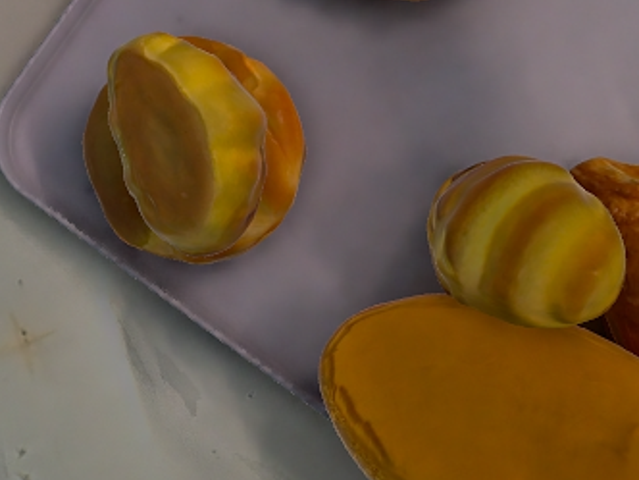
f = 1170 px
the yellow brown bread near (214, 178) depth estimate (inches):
19
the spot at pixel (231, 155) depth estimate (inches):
19
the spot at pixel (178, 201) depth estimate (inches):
19
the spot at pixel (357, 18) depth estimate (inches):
22
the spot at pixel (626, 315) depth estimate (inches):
19
